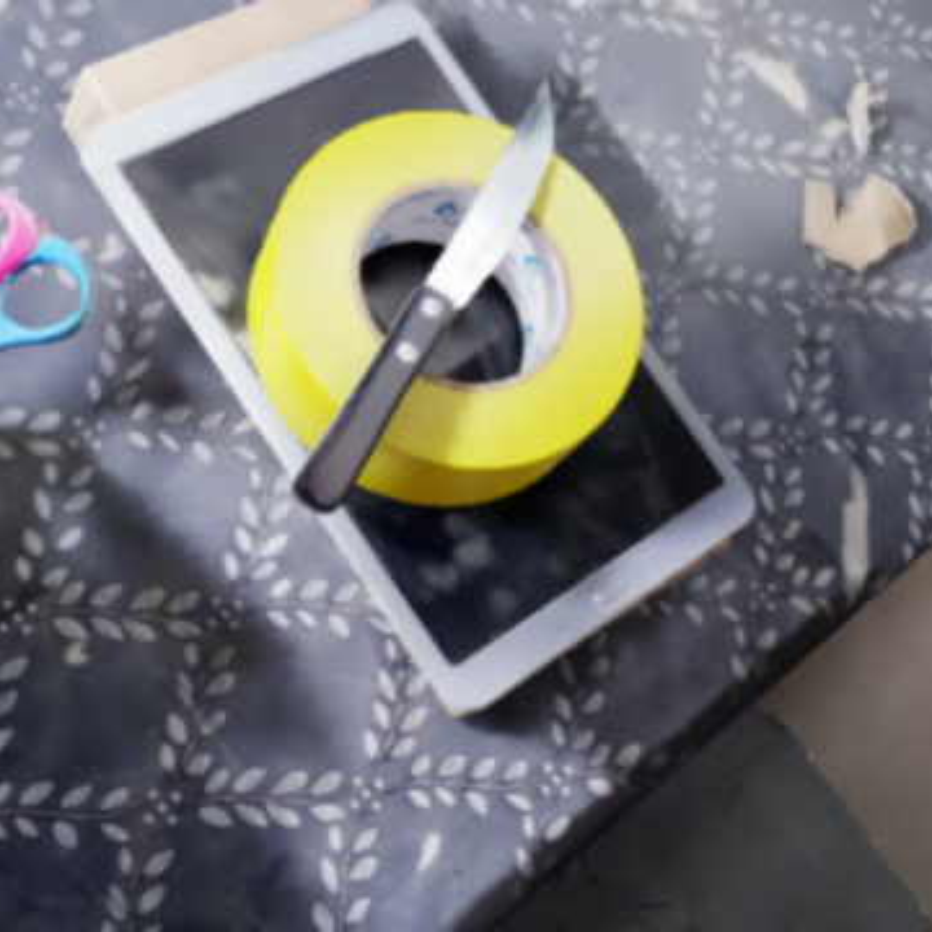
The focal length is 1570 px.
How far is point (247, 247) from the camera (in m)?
0.57
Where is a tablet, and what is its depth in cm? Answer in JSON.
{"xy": [664, 475], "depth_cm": 60.1}
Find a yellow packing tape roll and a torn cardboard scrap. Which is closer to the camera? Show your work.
Yellow packing tape roll: pixel (596, 345), depth ≈ 55.9 cm
Torn cardboard scrap: pixel (863, 218), depth ≈ 73.1 cm
Comparison: 55.9 < 73.1
Answer: yellow packing tape roll
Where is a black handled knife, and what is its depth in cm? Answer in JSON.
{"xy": [340, 451], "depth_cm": 49.6}
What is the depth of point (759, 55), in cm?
74.1
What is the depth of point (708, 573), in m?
0.65
